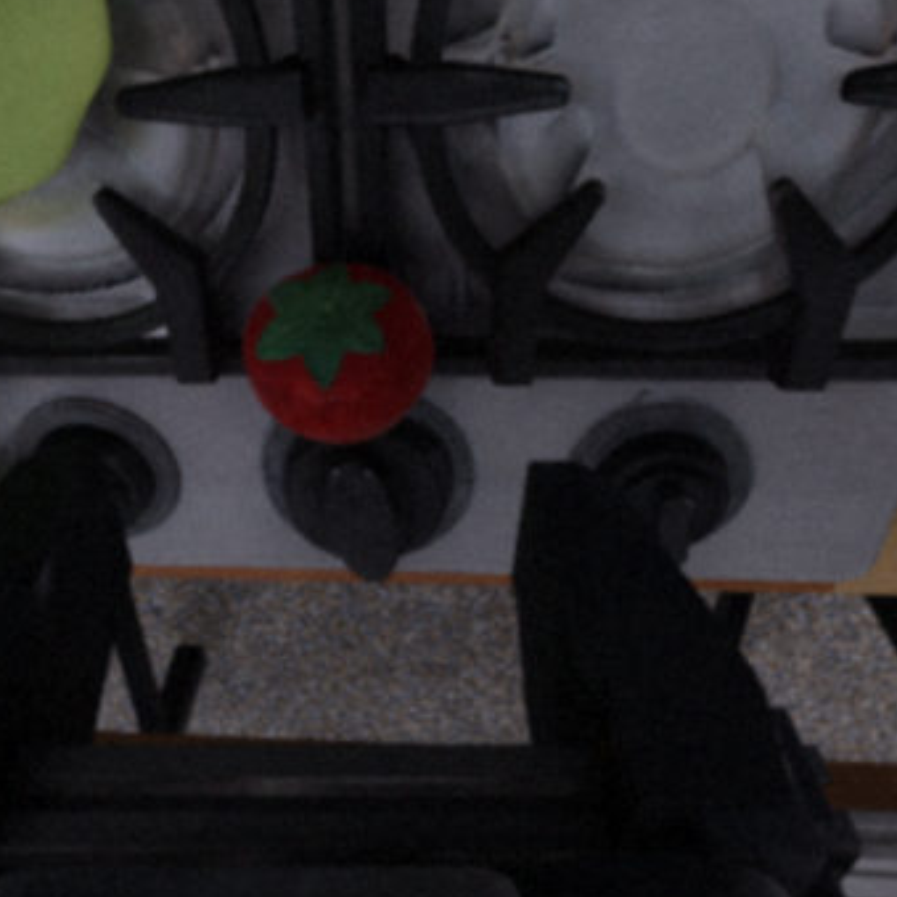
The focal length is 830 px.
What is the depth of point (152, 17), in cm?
16.8
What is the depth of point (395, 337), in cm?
16.6
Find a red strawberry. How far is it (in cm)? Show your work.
Position in the image: (332, 369)
Edge pixels: (244, 353), (433, 353)
Apparent span = 433 − 244 = 189 px
Physical span ≈ 3.9 cm
Depth = focal length × physical span / apparent span = 830 × 3.9 / 189 = 17.1 cm
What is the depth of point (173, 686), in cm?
102.1
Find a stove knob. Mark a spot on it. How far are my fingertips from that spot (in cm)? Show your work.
Where the fingertips would meet: at (322, 525), depth ≈ 11.2 cm
Stove knob: at (377, 504), depth ≈ 21.1 cm
Forward = object depth − fingertip depth = 21.1 − 11.2 = 9.9 cm
Right of the fingertips ≈ 0.8 cm
Down from the fingertips ≈ 0.7 cm
Distance = √(forward² + right² + down²) = √(9.9² + 0.8² + 0.7²) = 10.0 cm
